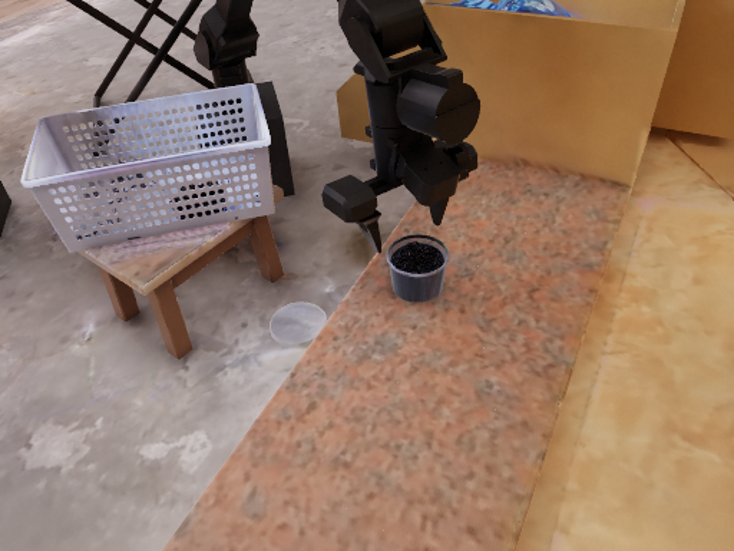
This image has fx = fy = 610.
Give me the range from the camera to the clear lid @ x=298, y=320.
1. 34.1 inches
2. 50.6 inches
1
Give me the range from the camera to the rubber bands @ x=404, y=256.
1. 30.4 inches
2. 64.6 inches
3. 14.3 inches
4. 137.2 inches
1
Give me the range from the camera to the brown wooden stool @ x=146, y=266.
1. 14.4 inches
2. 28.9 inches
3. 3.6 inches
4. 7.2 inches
2
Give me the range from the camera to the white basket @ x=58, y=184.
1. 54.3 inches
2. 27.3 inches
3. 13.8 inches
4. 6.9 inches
2
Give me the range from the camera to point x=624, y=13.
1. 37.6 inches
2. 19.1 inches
1
